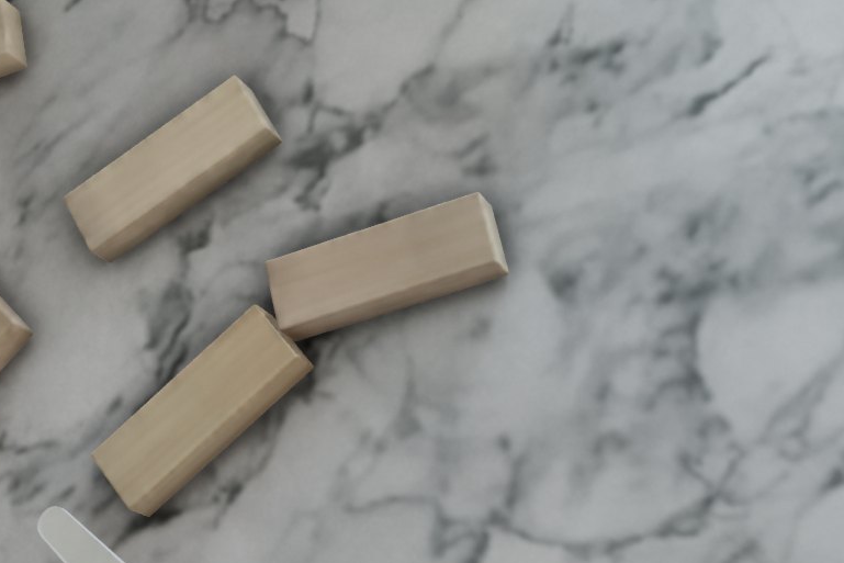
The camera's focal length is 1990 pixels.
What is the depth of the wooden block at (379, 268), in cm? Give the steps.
Real size ~ 7.7 cm
Endpoints: (273, 302), (498, 231)
Apparent size = sqrt((498 - 273)**2 + (302 - 231)**2) = 236 px
Depth = focal length * real size / apparent size = 1990 * 7.7 / 236 = 64.9 cm
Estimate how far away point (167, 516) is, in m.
0.659
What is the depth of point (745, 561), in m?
0.578
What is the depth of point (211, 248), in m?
0.685
